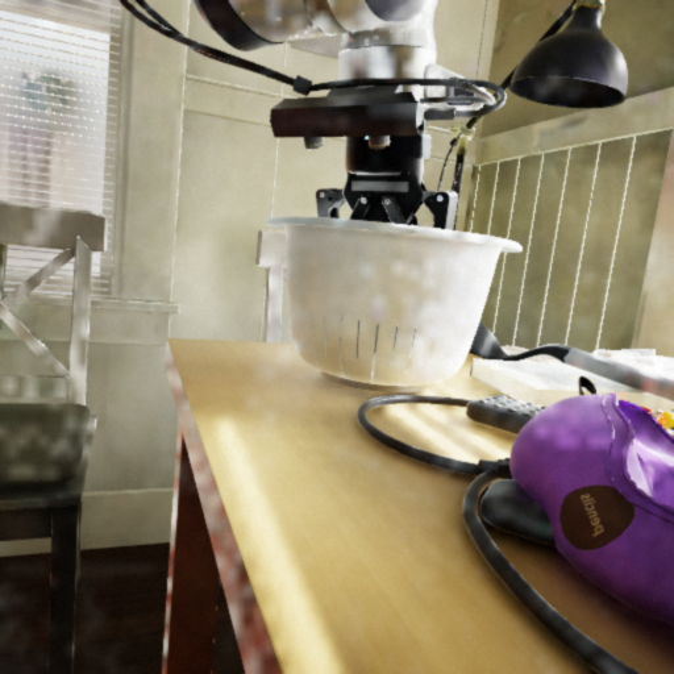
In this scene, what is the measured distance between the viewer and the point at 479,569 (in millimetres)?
245

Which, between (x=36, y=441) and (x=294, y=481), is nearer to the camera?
(x=294, y=481)

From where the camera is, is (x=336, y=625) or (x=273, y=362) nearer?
(x=336, y=625)

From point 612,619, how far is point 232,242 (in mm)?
1393

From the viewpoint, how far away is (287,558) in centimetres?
23.7

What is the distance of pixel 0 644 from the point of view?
3.708 ft

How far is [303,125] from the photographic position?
1.462 ft

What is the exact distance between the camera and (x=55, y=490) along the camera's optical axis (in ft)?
2.872

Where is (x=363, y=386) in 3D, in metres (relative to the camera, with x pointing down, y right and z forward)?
(0.049, 0.027, 0.546)

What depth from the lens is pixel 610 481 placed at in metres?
0.258

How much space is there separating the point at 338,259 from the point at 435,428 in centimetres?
17.0

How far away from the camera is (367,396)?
0.527 meters

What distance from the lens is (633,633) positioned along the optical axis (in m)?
0.211

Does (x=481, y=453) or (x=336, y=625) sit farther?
(x=481, y=453)

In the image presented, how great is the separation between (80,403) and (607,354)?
1.073 m

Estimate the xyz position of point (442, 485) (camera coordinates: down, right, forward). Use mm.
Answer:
(91, 65, 335)

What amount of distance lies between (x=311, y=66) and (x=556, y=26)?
63.5 centimetres
